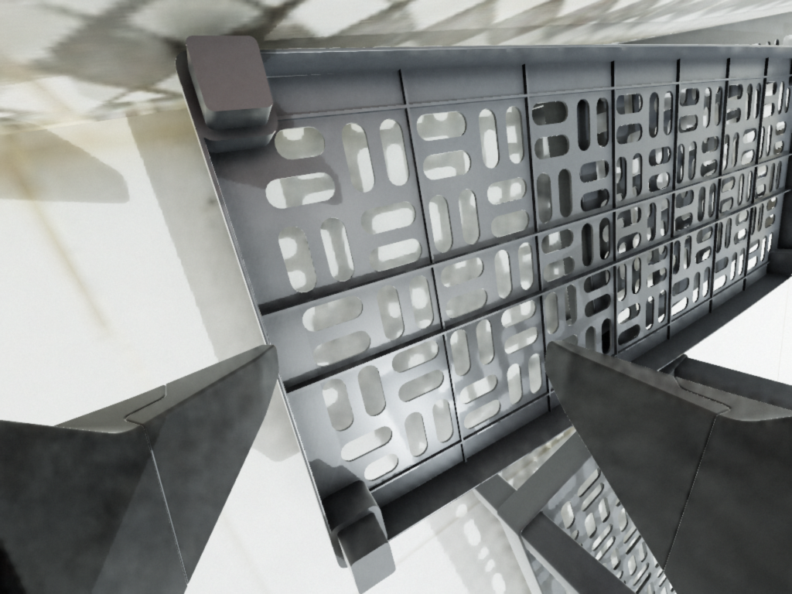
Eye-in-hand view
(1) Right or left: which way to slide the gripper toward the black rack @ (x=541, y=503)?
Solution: right
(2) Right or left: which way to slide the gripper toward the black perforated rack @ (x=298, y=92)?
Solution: left
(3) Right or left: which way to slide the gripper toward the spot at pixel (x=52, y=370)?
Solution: left
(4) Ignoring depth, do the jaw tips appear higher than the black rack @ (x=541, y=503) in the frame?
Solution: yes
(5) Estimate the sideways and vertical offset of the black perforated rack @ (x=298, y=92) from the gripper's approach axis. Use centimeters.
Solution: left: 4.4 / up: 8.9
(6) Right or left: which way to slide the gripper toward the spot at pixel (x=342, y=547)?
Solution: left
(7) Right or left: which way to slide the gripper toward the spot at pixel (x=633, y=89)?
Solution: right
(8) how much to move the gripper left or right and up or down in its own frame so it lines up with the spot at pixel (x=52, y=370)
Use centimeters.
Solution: left: 15.5 / down: 2.4
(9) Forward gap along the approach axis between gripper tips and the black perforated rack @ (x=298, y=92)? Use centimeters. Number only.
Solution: 5.9
